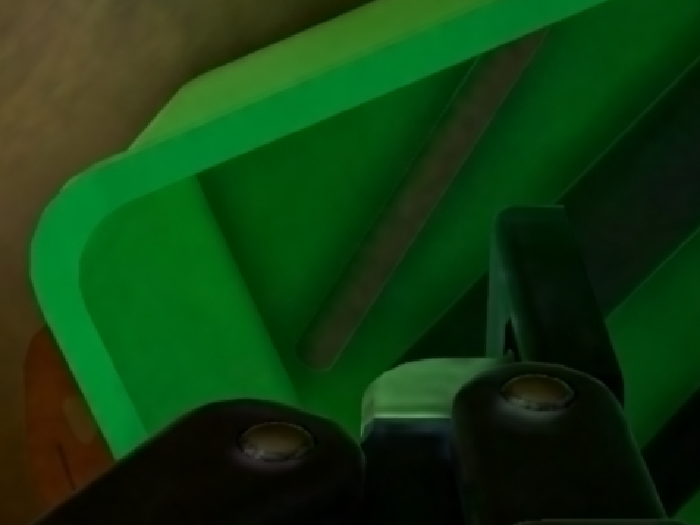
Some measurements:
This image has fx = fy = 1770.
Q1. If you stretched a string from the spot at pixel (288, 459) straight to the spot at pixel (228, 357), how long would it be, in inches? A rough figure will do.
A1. 4 in or so.

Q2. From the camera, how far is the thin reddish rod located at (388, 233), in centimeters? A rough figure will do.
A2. The depth is 23 cm.

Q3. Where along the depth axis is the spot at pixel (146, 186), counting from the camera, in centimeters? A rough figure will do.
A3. Roughly 17 cm from the viewpoint.

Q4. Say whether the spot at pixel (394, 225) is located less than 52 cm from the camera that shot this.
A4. Yes.

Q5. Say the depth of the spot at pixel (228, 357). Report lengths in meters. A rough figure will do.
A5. 0.22 m from the camera.

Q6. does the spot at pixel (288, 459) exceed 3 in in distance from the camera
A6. Yes.

